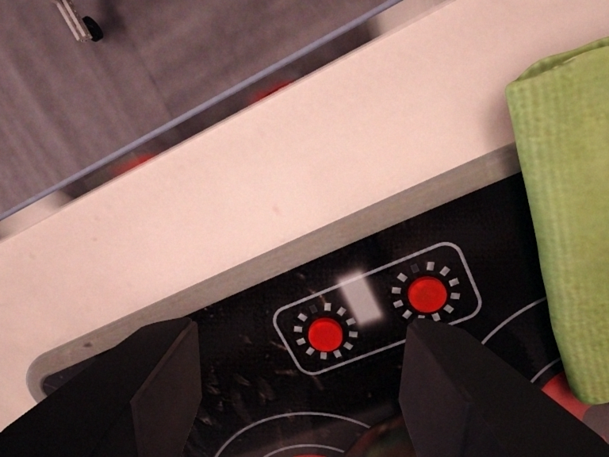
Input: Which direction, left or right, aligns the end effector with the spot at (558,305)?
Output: Right.
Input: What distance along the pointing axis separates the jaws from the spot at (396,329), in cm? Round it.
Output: 4cm or so.
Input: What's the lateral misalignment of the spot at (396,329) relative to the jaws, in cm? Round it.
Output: It's 3cm right.
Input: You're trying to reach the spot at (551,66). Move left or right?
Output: Going by the photo, right.
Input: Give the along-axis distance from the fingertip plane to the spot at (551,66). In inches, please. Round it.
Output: Roughly 1in ahead of the tips.
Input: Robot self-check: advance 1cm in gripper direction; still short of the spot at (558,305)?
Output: yes
